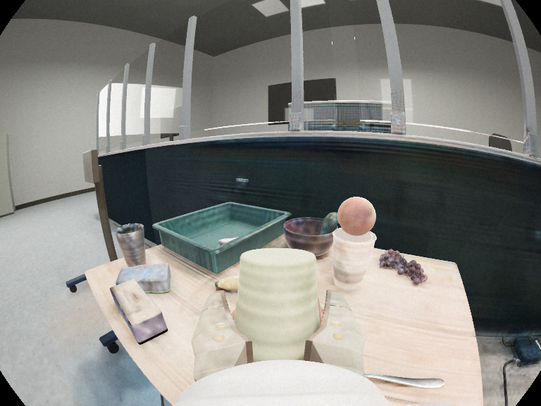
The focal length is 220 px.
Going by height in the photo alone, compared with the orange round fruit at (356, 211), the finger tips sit lower.
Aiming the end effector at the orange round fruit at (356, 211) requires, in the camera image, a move up.
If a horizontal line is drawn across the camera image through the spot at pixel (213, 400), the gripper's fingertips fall above it.
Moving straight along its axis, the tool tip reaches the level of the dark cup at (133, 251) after 23.4 cm.
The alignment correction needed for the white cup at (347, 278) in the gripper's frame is 14.2 cm to the right and 7.3 cm down.
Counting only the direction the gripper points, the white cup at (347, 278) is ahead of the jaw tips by 18.8 cm.
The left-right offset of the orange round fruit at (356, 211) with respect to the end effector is 14.2 cm to the right.
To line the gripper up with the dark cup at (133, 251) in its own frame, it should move 31.8 cm to the left and 4.3 cm down.
